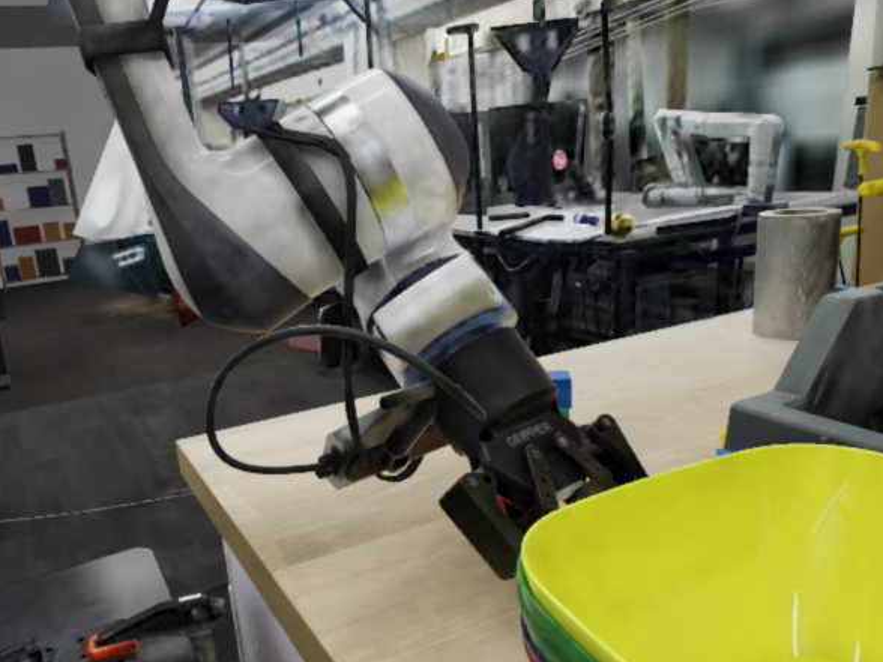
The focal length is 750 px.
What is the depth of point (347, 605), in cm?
48.1
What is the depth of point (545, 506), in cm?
41.7
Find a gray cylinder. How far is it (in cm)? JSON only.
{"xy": [796, 236], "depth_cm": 92.7}
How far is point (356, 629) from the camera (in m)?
0.455
